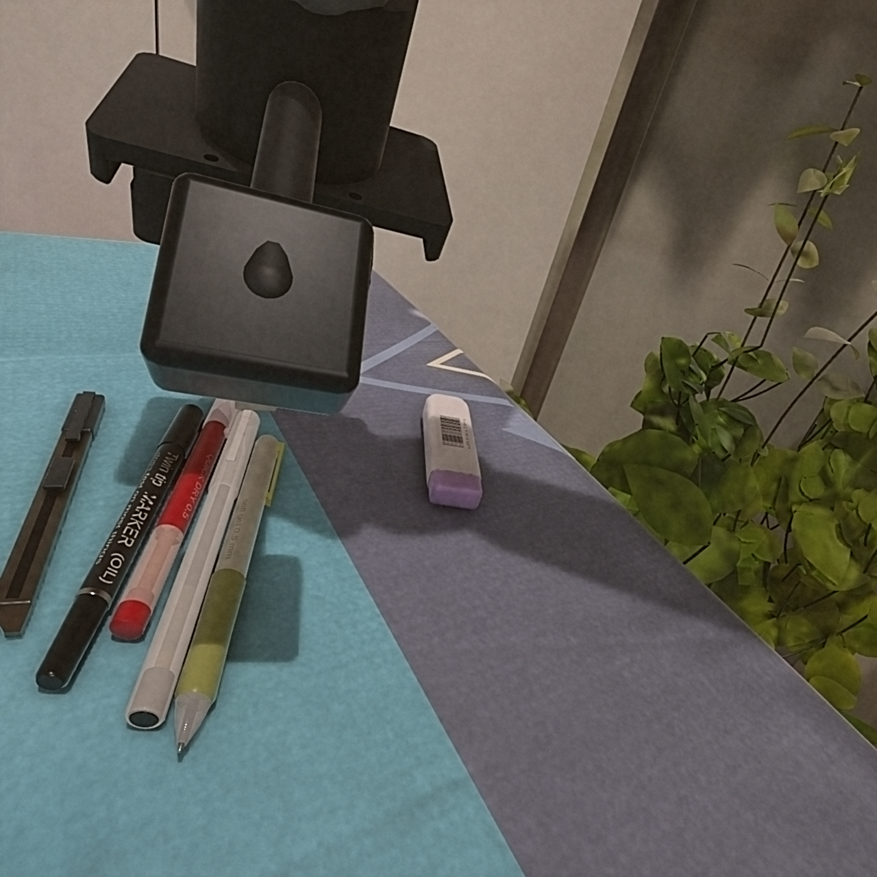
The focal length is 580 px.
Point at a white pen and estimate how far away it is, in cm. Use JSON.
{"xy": [175, 617], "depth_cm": 17.6}
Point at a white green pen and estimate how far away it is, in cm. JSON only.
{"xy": [196, 669], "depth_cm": 16.3}
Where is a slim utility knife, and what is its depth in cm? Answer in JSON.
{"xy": [44, 517], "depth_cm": 20.3}
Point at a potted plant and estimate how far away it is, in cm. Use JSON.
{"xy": [833, 484], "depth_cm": 53.3}
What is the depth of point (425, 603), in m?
0.219
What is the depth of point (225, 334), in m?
0.110
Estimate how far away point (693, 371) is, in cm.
50.8
